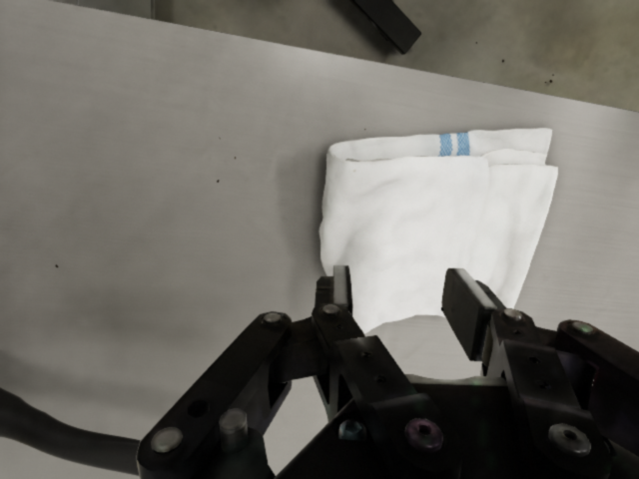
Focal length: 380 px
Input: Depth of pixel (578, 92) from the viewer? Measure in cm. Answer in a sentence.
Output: The range from the camera to pixel (578, 92) is 123.0 centimetres.
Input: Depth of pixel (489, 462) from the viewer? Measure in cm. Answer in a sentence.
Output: The range from the camera to pixel (489, 462) is 7.3 centimetres.
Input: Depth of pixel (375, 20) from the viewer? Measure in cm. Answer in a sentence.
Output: The range from the camera to pixel (375, 20) is 101.4 centimetres.
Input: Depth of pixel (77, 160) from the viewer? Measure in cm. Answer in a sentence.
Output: The range from the camera to pixel (77, 160) is 27.0 centimetres.
